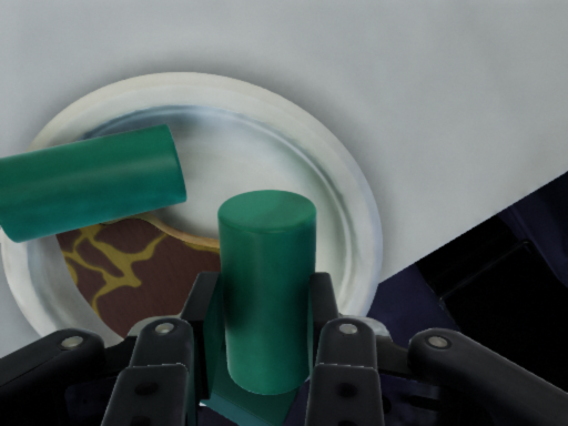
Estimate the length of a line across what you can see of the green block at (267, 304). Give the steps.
Real size ≈ 6.5 cm
Opposite edges: (267, 189), (267, 394)
Apparent size = 394 − 189 = 205 px
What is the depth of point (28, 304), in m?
0.207
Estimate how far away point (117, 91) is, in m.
0.173
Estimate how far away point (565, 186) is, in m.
1.054
